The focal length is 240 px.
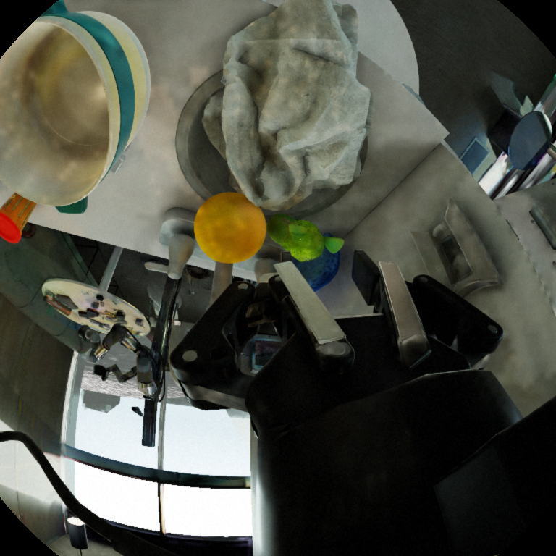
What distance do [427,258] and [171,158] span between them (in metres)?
0.223

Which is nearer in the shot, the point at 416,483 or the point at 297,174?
the point at 416,483

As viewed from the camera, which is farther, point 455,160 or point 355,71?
point 455,160

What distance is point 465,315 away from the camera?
8.5cm

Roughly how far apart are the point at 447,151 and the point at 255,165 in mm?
169

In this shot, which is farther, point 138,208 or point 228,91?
point 138,208

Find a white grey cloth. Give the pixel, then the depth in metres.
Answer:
(321,115), 0.118 metres

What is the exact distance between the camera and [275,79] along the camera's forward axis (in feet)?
0.381

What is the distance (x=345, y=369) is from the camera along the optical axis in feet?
0.221

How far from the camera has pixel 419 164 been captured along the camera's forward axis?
189 millimetres

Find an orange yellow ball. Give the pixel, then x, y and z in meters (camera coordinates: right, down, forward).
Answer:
[234, 223], at (-0.034, -0.042, 0.182)

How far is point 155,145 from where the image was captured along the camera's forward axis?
0.169 m

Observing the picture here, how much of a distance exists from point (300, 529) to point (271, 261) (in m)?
0.256

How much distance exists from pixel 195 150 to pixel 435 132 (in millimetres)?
218

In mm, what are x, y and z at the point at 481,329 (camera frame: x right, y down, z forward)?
(85, 22, 75)

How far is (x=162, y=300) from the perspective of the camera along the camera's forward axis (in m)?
1.741

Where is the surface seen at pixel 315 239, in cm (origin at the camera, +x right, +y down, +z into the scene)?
(3.2, -3.3, 20.4)

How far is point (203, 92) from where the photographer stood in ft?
0.445

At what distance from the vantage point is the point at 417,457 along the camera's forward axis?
2.5 centimetres

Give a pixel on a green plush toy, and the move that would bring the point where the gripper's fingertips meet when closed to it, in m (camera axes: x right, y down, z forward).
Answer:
(305,247), offset (-0.006, -0.014, 0.039)
